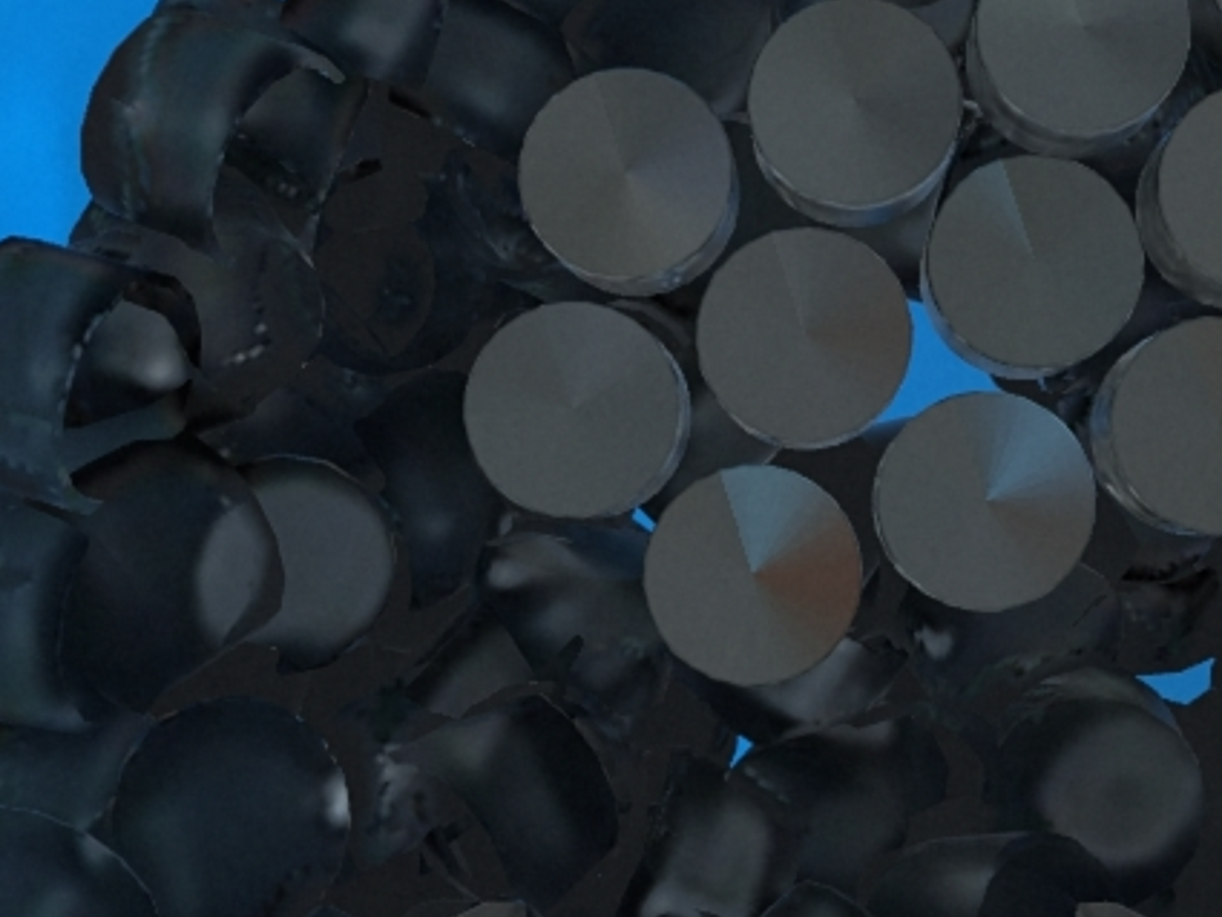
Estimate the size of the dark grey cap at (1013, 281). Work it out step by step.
Actual span: about 3.0 cm
Edges: (948, 347), (1112, 184)
Span in the image = sqrt((1112 - 948)^2 + (347 - 184)^2) = 231 px
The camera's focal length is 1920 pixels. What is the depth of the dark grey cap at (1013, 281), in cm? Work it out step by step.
Depth = focal length * actual span / span in the image = 1920 * 3.0 / 231 = 24.9 cm
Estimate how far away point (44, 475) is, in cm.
22.0
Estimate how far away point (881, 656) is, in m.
0.262
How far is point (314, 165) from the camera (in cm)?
25.0
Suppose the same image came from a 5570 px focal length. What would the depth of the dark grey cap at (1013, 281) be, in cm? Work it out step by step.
Depth = focal length * actual span / span in the image = 5570 * 3.0 / 231 = 72.3 cm
